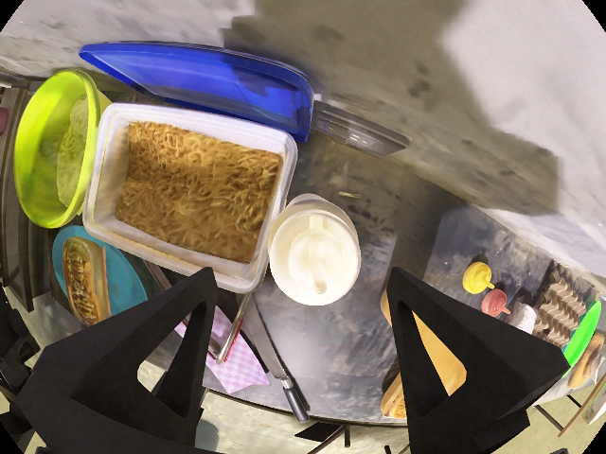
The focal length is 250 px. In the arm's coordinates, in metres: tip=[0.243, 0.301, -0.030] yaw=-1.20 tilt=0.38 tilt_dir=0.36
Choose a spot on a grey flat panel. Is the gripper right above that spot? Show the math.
Grey flat panel: pixel (346, 122)
Spot straight below the gripper: (302, 263)
Offset right in the picture: about 0.041 m
Offset up in the picture: about 0.100 m
Picture right, in the arm's axes = (cos(yaw), sin(yaw)) = (cos(-1.20), sin(-1.20)) = (0.362, -0.932)
Picture up, in the arm's axes = (-sin(yaw), cos(yaw)) = (0.932, 0.362)
Move = offset right * picture right + offset up * picture up = 0.041 * (0.362, -0.932) + 0.100 * (0.932, 0.362) = (0.108, -0.002) m
Target = tip + move = (0.243, 0.301) + (0.108, -0.002) = (0.351, 0.299) m
Length of the move = sqrt(0.108^2 + (-0.002)^2) = 0.108 m
Lined up (within 0.02 m)? 0.108 >= 0.02, so no
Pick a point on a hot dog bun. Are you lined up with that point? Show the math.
Hot dog bun: pixel (82, 253)
Spot straight below the gripper: (302, 263)
Offset right in the picture: about -0.358 m
Offset up in the picture: about -0.050 m (as if seen from straight overhead; perspective puts the point's pixel above the landing spot)
Picture right, in the arm's axes = (cos(yaw), sin(yaw)) = (cos(-1.20), sin(-1.20)) = (0.362, -0.932)
Picture up, in the arm's axes = (-sin(yaw), cos(yaw)) = (0.932, 0.362)
Move = offset right * picture right + offset up * picture up = -0.358 * (0.362, -0.932) + (-0.050) * (0.932, 0.362) = (-0.176, 0.316) m
Target = tip + move = (0.243, 0.301) + (-0.176, 0.316) = (0.067, 0.617) m
Length of the move = sqrt((-0.176)^2 + 0.316^2) = 0.362 m
Lined up (within 0.02 m)? 0.362 >= 0.02, so no
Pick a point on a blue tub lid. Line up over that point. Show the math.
Blue tub lid: pixel (237, 87)
Spot straight below the gripper: (302, 263)
Offset right in the picture: about -0.061 m
Offset up in the picture: about 0.136 m
Picture right, in the arm's axes = (cos(yaw), sin(yaw)) = (cos(-1.20), sin(-1.20)) = (0.362, -0.932)
Picture up, in the arm's axes = (-sin(yaw), cos(yaw)) = (0.932, 0.362)
Move = offset right * picture right + offset up * picture up = -0.061 * (0.362, -0.932) + 0.136 * (0.932, 0.362) = (0.105, 0.106) m
Target = tip + move = (0.243, 0.301) + (0.105, 0.106) = (0.348, 0.407) m
Length of the move = sqrt(0.105^2 + 0.106^2) = 0.149 m
Lined up already (within 0.02 m)? 0.149 >= 0.02, so no
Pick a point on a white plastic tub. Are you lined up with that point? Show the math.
White plastic tub: pixel (101, 216)
Spot straight below the gripper: (302, 263)
Offset right in the picture: about -0.278 m
Offset up in the picture: about 0.011 m
Picture right, in the arm's axes = (cos(yaw), sin(yaw)) = (cos(-1.20), sin(-1.20)) = (0.362, -0.932)
Picture up, in the arm's axes = (-sin(yaw), cos(yaw)) = (0.932, 0.362)
Move = offset right * picture right + offset up * picture up = -0.278 * (0.362, -0.932) + 0.011 * (0.932, 0.362) = (-0.090, 0.263) m
Target = tip + move = (0.243, 0.301) + (-0.090, 0.263) = (0.153, 0.564) m
Length of the move = sqrt((-0.090)^2 + 0.263^2) = 0.278 m
Lined up (within 0.02 m)? 0.278 >= 0.02, so no
